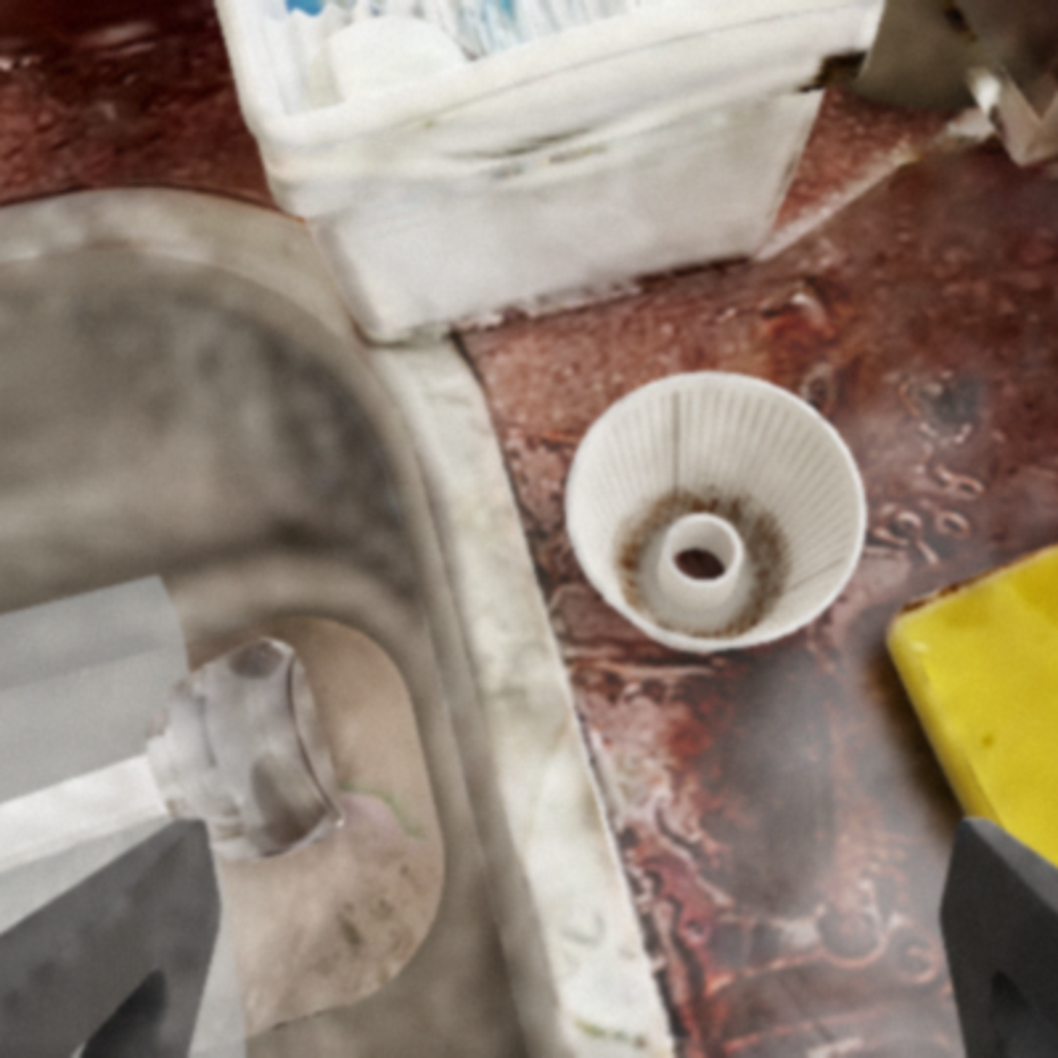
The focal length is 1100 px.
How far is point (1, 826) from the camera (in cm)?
42.1
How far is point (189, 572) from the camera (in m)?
0.483
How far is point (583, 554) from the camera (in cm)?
22.2
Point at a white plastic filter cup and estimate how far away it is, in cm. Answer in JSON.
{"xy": [686, 450], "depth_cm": 25.7}
